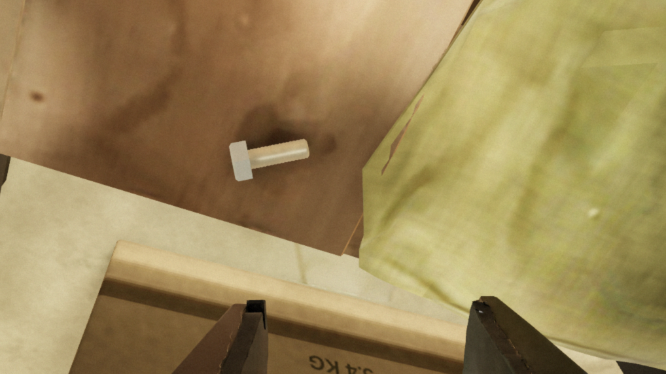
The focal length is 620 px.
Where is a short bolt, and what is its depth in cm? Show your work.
Position in the image: (241, 157)
Edge pixels: (232, 162), (307, 147)
Size in pixels = √((307 - 232)² + (162 - 147)²) = 76 px
Real size ≈ 1.9 cm
Depth = focal length · real size / size in pixels = 620 · 1.9 / 76 = 15.5 cm
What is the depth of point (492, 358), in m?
0.080
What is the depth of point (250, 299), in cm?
51.6
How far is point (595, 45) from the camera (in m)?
0.163
